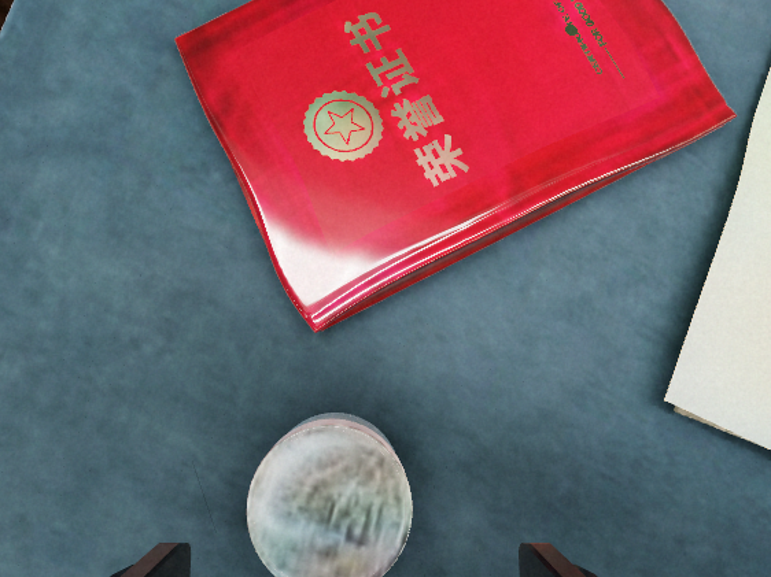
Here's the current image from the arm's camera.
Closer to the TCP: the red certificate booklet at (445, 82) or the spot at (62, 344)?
The spot at (62, 344) sits closer.
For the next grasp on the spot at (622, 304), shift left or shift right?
Confirmed: right.
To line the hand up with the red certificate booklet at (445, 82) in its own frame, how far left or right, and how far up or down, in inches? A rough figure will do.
Go 2 inches right and 7 inches up.
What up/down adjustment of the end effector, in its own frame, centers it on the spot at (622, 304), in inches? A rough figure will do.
That's 3 inches up, gripper frame.
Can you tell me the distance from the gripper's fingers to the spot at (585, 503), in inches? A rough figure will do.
It's 5 inches.
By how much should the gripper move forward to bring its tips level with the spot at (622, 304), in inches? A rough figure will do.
Close to 3 inches.
